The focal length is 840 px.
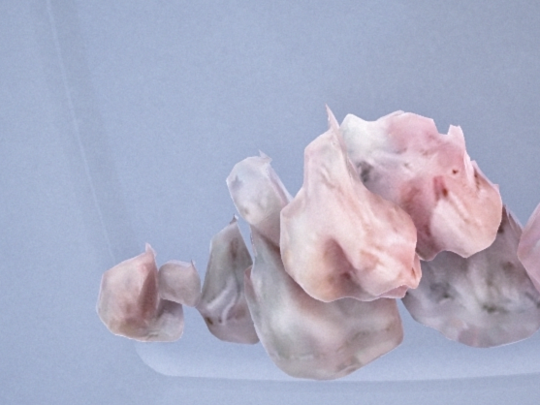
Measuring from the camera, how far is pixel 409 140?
162mm

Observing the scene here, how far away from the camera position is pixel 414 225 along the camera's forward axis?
165 millimetres

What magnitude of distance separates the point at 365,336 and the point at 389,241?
30 millimetres

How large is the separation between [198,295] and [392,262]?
5.6 cm

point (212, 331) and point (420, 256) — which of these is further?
point (212, 331)

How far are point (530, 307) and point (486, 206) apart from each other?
24mm

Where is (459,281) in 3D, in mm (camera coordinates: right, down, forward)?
(39, 16, 173)

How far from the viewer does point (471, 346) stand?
17.6cm

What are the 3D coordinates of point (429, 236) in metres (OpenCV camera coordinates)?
(0.032, 0.007, 0.166)

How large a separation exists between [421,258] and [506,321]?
0.86 inches

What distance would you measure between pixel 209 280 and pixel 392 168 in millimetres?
54

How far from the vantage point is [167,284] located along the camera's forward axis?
196 millimetres

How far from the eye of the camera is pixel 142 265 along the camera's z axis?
0.195 metres

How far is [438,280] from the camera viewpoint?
0.176 metres

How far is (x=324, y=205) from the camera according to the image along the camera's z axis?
0.161 m

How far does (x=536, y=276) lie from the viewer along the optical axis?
0.158m

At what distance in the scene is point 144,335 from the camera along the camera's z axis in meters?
0.198

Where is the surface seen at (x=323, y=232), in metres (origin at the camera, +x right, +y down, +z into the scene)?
(0.010, 0.006, 0.160)

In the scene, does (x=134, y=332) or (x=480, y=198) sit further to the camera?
(x=134, y=332)

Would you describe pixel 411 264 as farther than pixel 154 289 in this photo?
No
